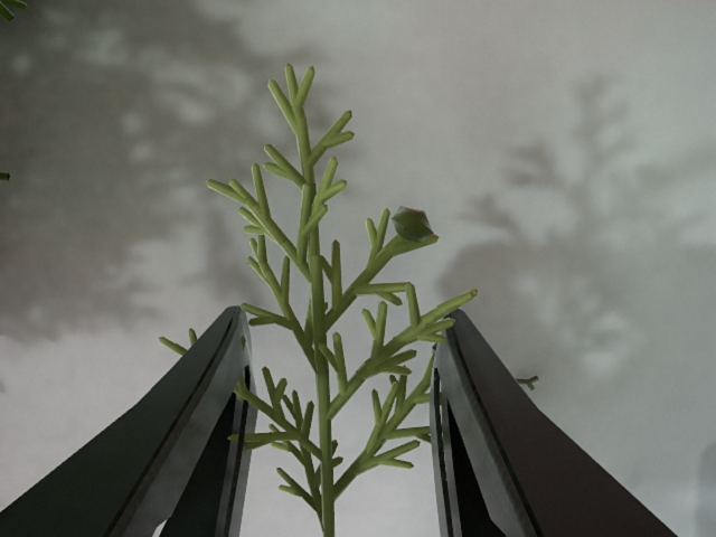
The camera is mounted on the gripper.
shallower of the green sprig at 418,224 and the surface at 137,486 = The surface at 137,486.
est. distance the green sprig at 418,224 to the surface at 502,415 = 4 centimeters.
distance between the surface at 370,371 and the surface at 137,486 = 5 centimeters.
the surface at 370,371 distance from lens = 10 centimeters.
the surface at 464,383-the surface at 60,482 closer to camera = The surface at 60,482.
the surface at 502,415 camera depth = 7 centimeters.
